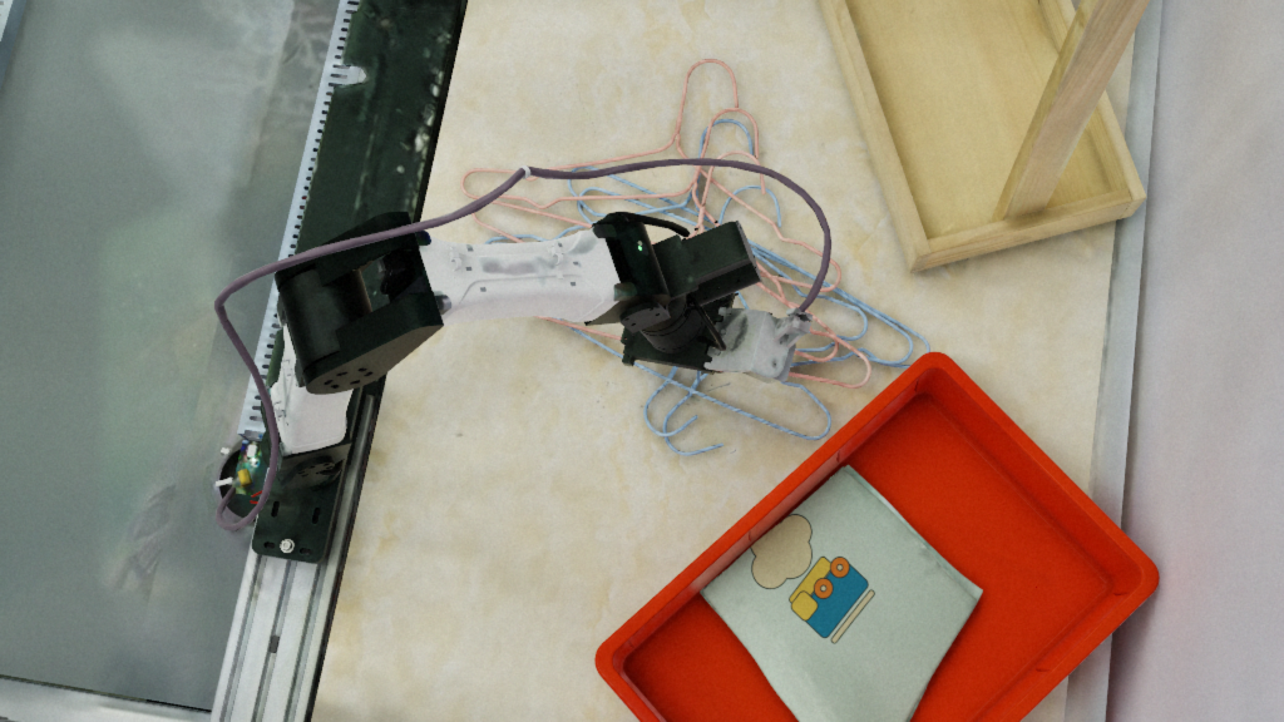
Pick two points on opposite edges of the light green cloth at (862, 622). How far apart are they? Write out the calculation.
Actual span ≈ 20.6 cm
Edges: (777, 525), (924, 693)
Span in pixels = sqrt((924 - 777)^2 + (693 - 525)^2) = 223 px
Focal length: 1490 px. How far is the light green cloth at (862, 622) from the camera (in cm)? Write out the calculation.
Distance = focal length * actual span / span in pixels = 1490 * 20.6 / 223 = 137.6 cm
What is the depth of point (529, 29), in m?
1.591
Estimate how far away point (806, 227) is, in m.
1.525
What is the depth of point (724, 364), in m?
1.341
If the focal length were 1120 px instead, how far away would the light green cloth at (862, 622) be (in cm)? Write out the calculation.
Distance = focal length * actual span / span in pixels = 1120 * 20.6 / 223 = 103.5 cm
